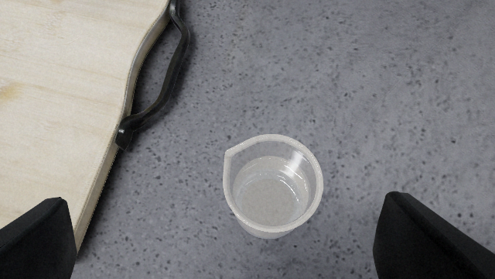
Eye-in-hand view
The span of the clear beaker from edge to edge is 0.048 meters.
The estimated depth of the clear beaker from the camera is 0.215 meters.
